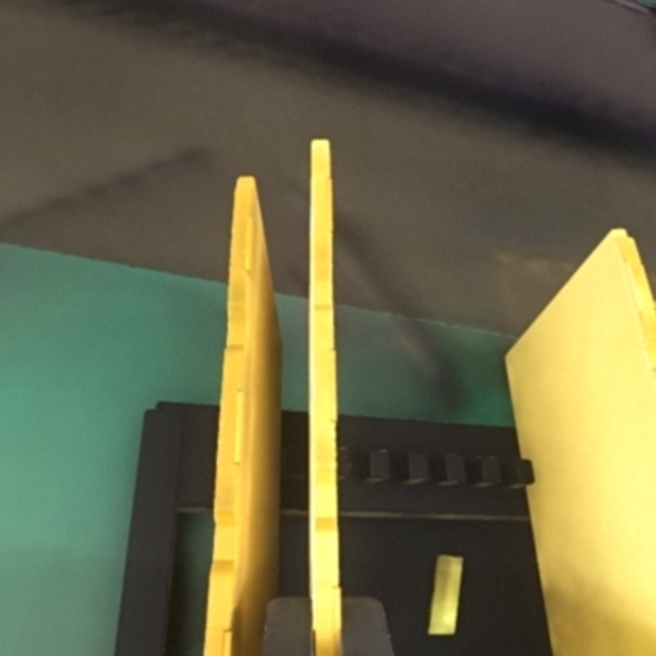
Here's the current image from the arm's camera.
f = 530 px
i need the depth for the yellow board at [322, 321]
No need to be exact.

11 centimeters

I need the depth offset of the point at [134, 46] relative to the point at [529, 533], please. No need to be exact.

6 centimeters

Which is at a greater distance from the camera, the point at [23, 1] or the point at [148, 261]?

the point at [23, 1]

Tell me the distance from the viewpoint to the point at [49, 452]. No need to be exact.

21 centimeters

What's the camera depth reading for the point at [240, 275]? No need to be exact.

12 centimeters

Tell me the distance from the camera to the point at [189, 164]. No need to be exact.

29 centimeters

